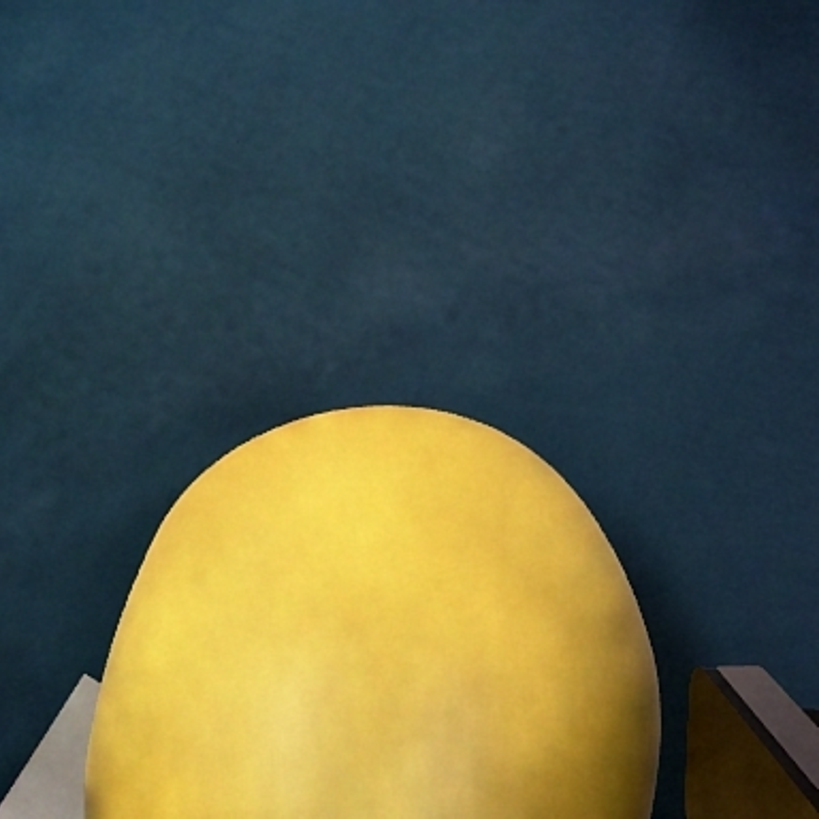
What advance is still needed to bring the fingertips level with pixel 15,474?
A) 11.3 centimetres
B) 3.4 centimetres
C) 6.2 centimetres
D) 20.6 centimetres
C
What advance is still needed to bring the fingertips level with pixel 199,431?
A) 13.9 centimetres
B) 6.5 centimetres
B
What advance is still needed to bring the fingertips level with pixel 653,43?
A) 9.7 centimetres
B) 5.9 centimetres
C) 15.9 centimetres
A
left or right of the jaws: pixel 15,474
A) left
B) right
A
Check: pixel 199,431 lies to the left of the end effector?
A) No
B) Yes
B
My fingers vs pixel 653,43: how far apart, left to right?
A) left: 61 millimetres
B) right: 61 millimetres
B
